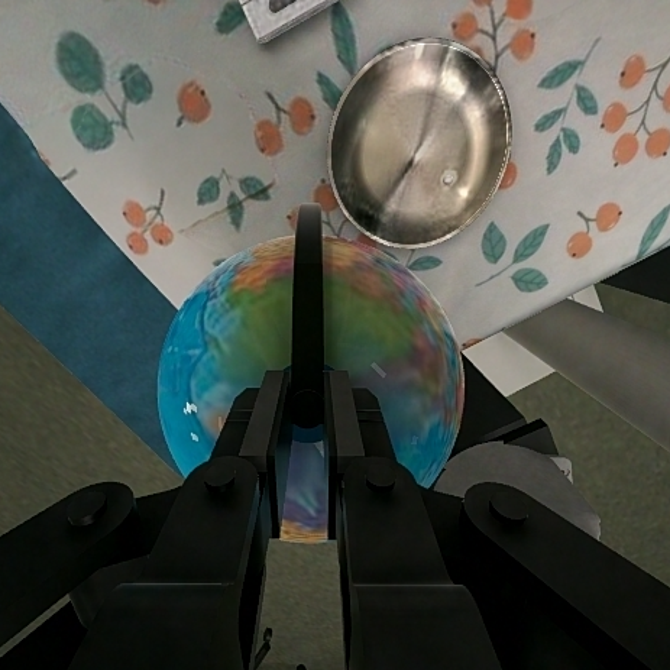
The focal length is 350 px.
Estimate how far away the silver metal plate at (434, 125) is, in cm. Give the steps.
Physical size: about 14.3 cm
Edge pixels: (338, 102), (500, 183)
Size in the image = sqrt((500 - 338)^2 + (183 - 102)^2) = 181 px
Distance = focal length * physical size / size in the image = 350 * 14.3 / 181 = 27.7 cm
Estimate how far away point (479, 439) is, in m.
0.408
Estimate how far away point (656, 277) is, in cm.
61.1
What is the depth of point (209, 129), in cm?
27.9
